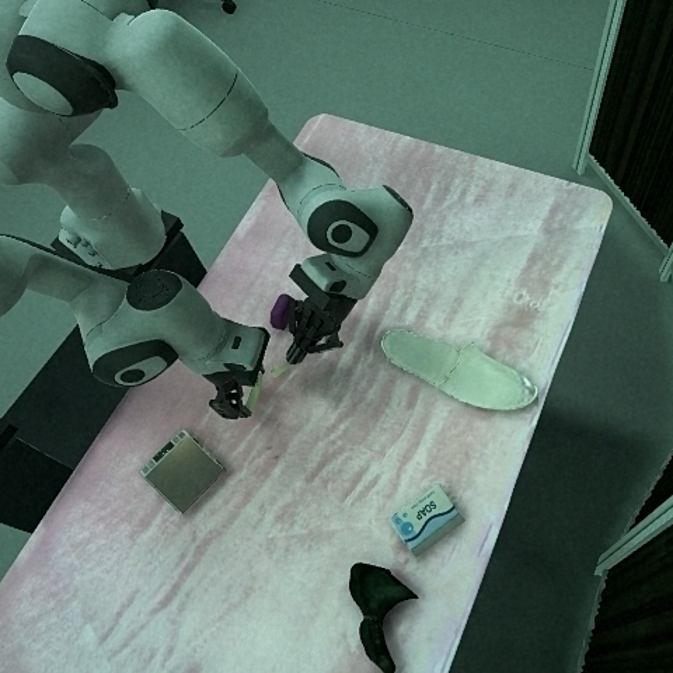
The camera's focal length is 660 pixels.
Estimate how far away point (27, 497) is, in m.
1.267
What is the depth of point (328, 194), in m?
0.982
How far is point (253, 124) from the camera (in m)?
0.839
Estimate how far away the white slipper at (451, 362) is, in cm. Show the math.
Real size ≈ 28.2 cm
Edge pixels: (392, 330), (528, 405)
Apparent size = sqrt((528 - 392)^2 + (405 - 330)^2) = 155 px
Distance = focal length * real size / apparent size = 660 * 28.2 / 155 = 120.1 cm
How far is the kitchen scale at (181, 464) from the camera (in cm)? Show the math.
Real size ≈ 10.2 cm
Edge pixels: (160, 494), (205, 448)
Apparent size = sqrt((205 - 160)^2 + (494 - 448)^2) = 64 px
Distance = focal length * real size / apparent size = 660 * 10.2 / 64 = 105.2 cm
